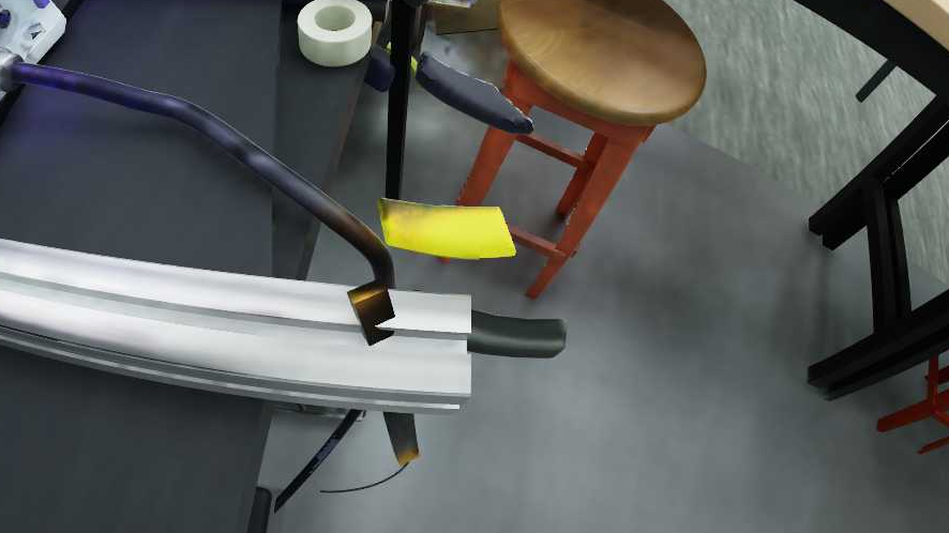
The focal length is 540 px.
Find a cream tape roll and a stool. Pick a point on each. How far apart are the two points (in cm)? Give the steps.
Cream tape roll: pixel (350, 42), depth ≈ 29.2 cm
Stool: pixel (606, 44), depth ≈ 70.4 cm
Gap in the image plane ≈ 33.0 cm
Depth gap = 70.4 − 29.2 = 41.2 cm
Total distance = √(gap in the image plane² + depth gap²) = √(33.0² + 41.2²) = 52.8 cm
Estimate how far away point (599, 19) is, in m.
0.732
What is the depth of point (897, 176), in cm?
109.2
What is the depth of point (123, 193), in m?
0.233
